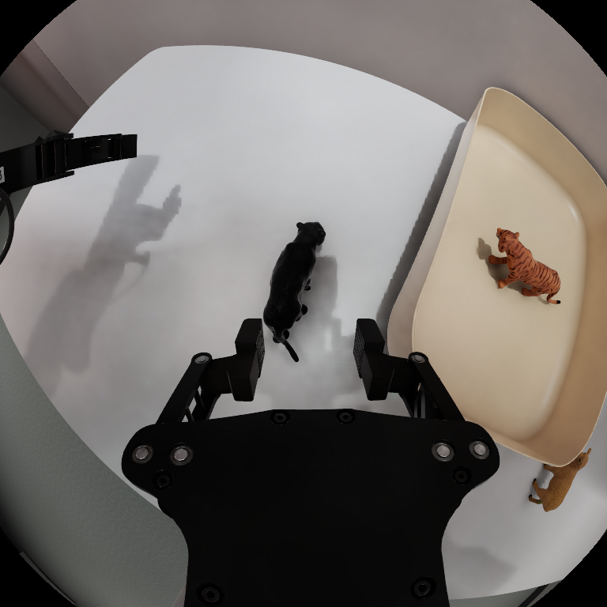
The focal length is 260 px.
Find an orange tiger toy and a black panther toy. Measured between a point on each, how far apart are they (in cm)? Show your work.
Orange tiger toy: pixel (518, 270), depth ≈ 17.0 cm
Black panther toy: pixel (282, 291), depth ≈ 16.3 cm
Gap in the image plane ≈ 19.9 cm
Depth gap = 17.0 - 16.3 = 0.7 cm
Total distance = √(gap in the image plane² + depth gap²) = √(19.9² + 0.7²) = 19.9 cm
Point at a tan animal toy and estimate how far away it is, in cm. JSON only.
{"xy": [548, 469], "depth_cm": 16.7}
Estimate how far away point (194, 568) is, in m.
0.025
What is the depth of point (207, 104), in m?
0.254
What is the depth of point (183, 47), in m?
0.288
